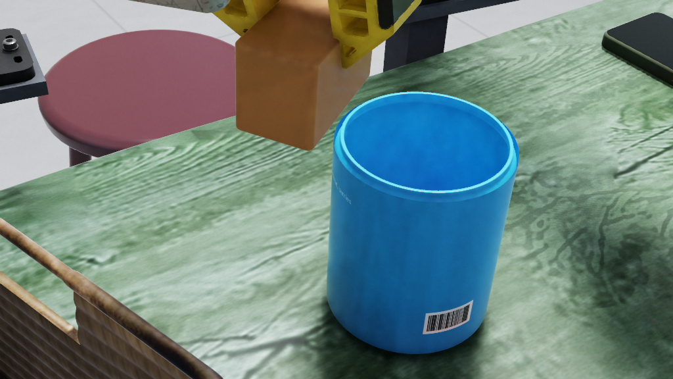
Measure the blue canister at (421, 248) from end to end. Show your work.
True size: about 14.5 cm
Opposite edges: (416, 353), (429, 92)
Apparent size = sqrt((429 - 416)^2 + (353 - 92)^2) = 261 px
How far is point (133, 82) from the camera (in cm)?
125.4
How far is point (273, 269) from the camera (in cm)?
53.6
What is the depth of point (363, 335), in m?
0.487
